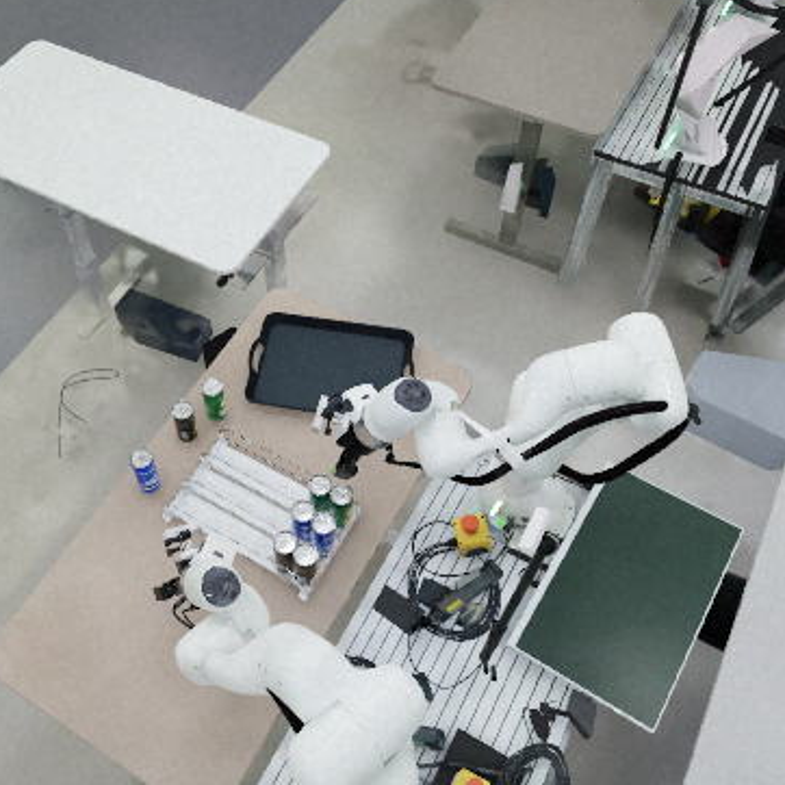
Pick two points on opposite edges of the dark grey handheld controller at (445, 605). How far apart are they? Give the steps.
Real size ≈ 25.8 cm
Edge pixels: (410, 633), (496, 566)
Size in pixels = √((496 − 410)² + (633 − 566)²) = 109 px
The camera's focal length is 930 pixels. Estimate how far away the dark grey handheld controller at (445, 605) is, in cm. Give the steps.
Distance = focal length × real size ÷ size in pixels = 930 × 25.8 ÷ 109 = 220.1 cm
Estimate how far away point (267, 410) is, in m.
2.30
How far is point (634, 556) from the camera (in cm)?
212.0
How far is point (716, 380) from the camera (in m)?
3.10
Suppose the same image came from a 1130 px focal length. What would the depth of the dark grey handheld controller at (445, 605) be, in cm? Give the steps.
Distance = focal length × real size ÷ size in pixels = 1130 × 25.8 ÷ 109 = 267.5 cm
